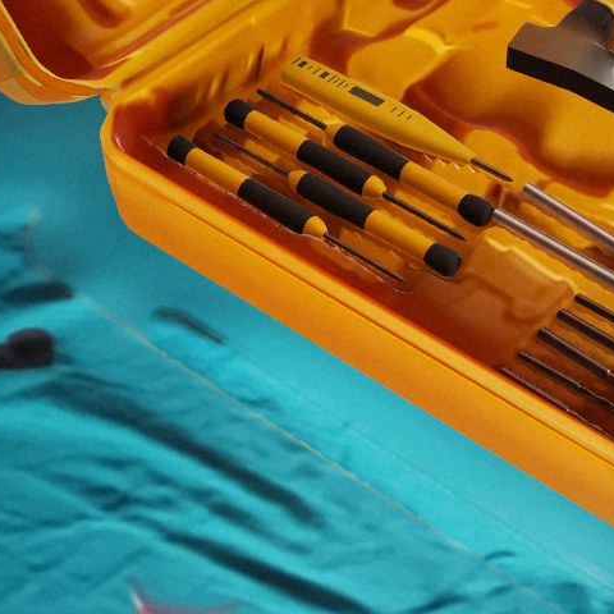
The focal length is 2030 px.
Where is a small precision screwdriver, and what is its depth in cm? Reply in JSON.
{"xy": [333, 200], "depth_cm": 80.8}
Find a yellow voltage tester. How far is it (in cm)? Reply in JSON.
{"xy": [306, 74], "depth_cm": 86.2}
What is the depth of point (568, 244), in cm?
79.0
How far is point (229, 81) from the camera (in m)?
0.848
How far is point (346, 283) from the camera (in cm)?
73.1
